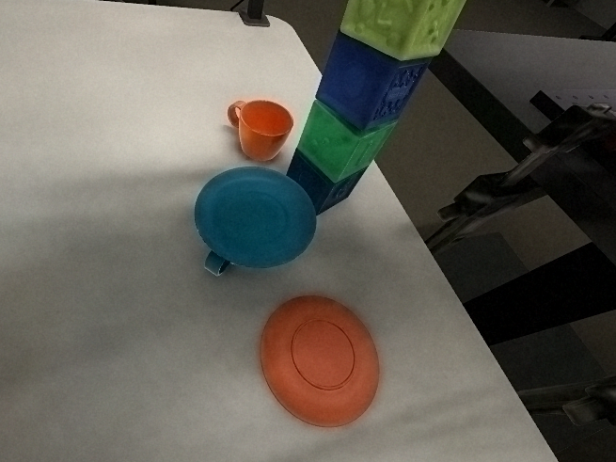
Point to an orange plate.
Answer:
(319, 362)

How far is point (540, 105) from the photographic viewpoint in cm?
34.1

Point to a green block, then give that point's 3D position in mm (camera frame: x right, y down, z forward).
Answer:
[340, 144], at (22, -72, 269)

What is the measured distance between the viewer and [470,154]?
176.2cm

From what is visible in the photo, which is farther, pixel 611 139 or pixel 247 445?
pixel 611 139

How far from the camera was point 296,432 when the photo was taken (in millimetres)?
219

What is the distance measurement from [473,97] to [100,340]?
40.6 cm

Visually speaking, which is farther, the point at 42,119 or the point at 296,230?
the point at 42,119

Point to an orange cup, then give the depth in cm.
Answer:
(265,119), 36.0 cm

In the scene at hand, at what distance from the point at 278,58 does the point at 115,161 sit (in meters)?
0.315

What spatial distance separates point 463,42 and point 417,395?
0.382m

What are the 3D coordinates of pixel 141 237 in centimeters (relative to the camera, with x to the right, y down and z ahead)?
(-15.0, 0.6, 25.5)

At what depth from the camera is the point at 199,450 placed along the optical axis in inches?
7.62

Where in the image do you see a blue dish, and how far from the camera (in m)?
(249,207), 0.255 m

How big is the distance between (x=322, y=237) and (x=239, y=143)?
148 mm

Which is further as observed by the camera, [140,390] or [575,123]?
[575,123]

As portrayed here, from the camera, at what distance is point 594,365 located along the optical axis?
37.77 inches

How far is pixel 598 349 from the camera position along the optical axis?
1.280 meters

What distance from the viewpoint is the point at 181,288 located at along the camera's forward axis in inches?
9.60

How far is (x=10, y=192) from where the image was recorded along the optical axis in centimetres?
23.6

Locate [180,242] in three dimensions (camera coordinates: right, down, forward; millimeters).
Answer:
(-119, 10, 265)
